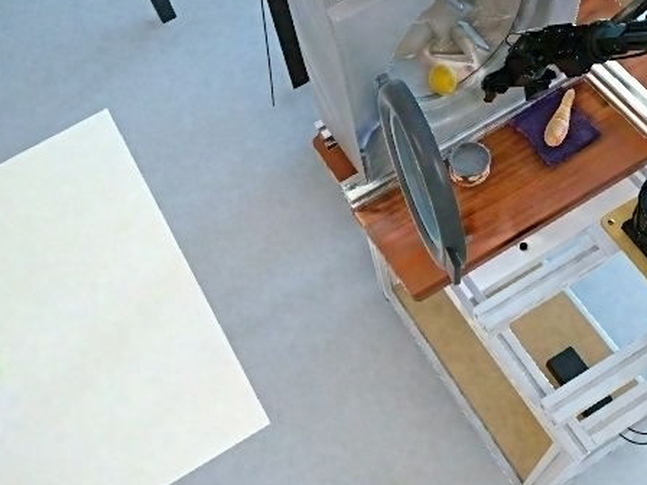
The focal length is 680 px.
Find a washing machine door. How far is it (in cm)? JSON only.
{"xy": [400, 139], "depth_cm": 91.1}
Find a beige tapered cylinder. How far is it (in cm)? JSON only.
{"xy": [555, 134], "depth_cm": 105.7}
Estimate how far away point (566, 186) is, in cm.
107.2
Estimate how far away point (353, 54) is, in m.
0.817
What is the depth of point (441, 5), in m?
1.006
